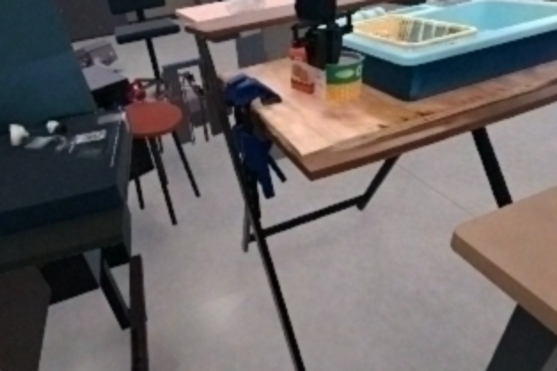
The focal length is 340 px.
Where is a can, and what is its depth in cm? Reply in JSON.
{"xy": [336, 87], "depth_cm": 47.3}
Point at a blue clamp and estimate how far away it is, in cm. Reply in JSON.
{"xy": [254, 157], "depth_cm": 61.5}
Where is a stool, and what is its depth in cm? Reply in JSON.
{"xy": [153, 121], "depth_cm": 130.7}
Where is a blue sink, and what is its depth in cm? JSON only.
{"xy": [398, 71], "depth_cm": 49.5}
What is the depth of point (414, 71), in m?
0.479
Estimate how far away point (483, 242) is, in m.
0.313
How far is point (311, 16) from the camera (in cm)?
44.1
